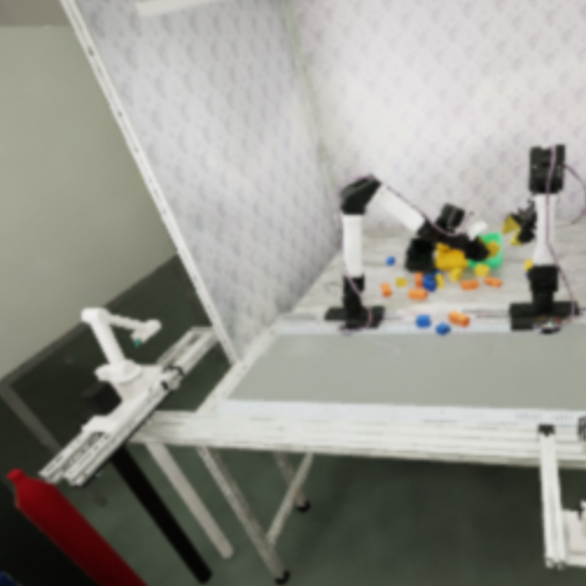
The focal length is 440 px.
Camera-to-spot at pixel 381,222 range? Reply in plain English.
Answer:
6.9 feet from the camera.
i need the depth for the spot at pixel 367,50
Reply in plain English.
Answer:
Somewhere near 5.9 feet.
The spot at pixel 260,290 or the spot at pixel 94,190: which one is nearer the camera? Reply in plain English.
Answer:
Looks like the spot at pixel 260,290.
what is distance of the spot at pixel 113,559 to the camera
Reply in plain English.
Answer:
Close to 5.1 feet.
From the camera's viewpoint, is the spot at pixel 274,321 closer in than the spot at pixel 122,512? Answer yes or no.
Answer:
yes
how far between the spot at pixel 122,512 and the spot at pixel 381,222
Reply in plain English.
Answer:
It's about 5.7 feet.
